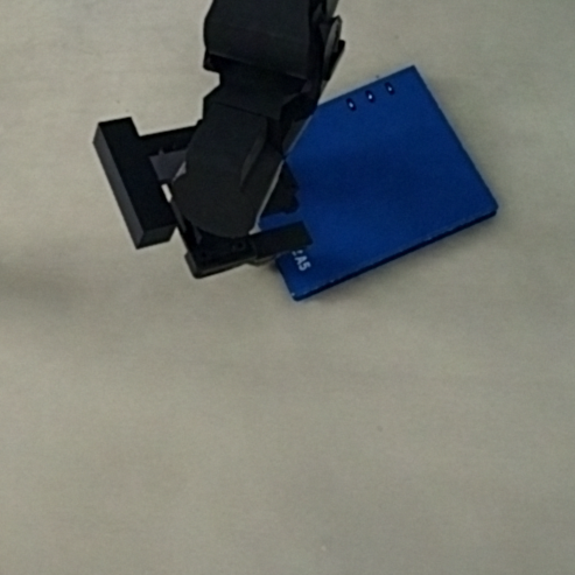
the spot at pixel <364, 512> camera range: 67.1 centimetres.
depth at the spot at pixel <562, 110>: 77.0 centimetres.
distance between the spot at pixel <102, 196> and the spot at pixel <562, 110>: 42.0 centimetres.
3D distance between the spot at pixel <4, 264> and the spot at pixel <246, 245>: 24.8 centimetres.
